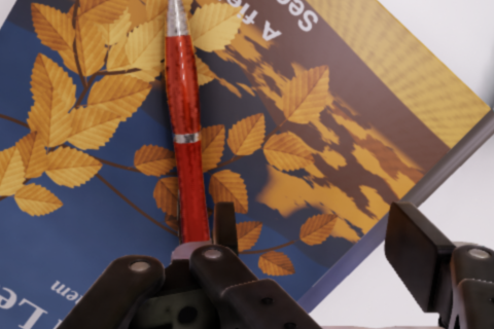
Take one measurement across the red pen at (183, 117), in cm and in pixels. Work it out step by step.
Physical size ≈ 1.2 cm
Edges: (170, 119), (200, 116)
Apparent size = √((200 − 170)² + (119 − 116)²) = 30 px
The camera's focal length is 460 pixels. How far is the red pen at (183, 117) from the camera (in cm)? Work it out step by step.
Depth = focal length × physical size / apparent size = 460 × 1.2 / 30 = 18.4 cm
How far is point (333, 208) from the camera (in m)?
0.213
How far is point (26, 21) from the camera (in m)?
0.182
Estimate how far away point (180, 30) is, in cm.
17.4
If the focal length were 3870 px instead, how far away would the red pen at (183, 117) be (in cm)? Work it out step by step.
Depth = focal length × physical size / apparent size = 3870 × 1.2 / 30 = 154.8 cm
